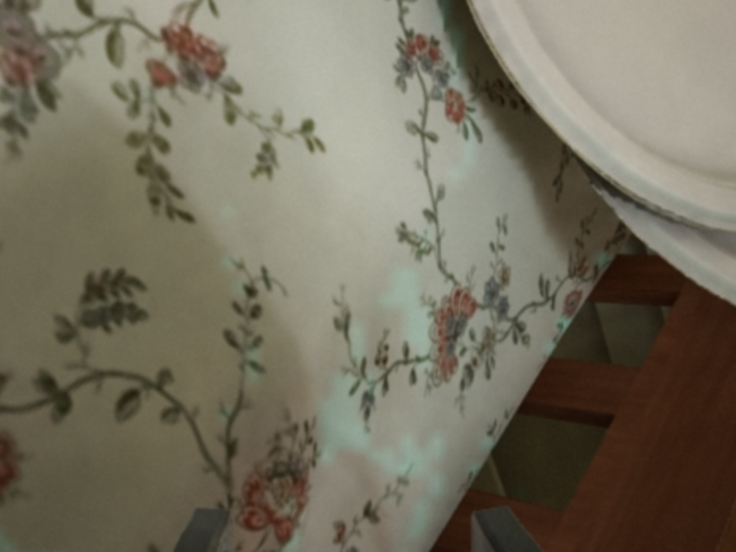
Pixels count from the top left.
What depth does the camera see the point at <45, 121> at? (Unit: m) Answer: 0.239 m
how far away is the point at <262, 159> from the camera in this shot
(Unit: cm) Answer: 29.6 cm
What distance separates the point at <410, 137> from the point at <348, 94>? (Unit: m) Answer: 0.034 m
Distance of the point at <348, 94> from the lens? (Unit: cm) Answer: 32.9 cm
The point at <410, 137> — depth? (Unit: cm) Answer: 34.9 cm
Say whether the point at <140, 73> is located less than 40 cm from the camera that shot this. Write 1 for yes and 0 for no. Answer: 1
